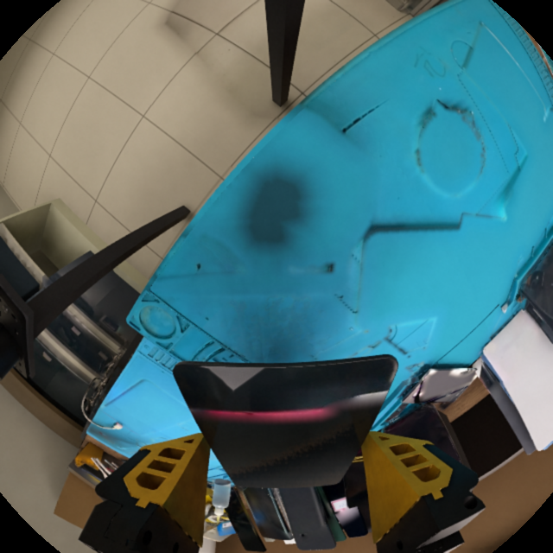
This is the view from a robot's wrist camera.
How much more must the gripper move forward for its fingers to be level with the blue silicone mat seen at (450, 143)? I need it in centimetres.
Moving straight along its axis, the tool tip reaches the level of the blue silicone mat seen at (450, 143) after 4.0 centimetres.
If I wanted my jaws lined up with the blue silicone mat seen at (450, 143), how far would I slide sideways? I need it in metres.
The left/right displacement of the blue silicone mat seen at (450, 143) relative to the tool tip is 0.109 metres to the right.
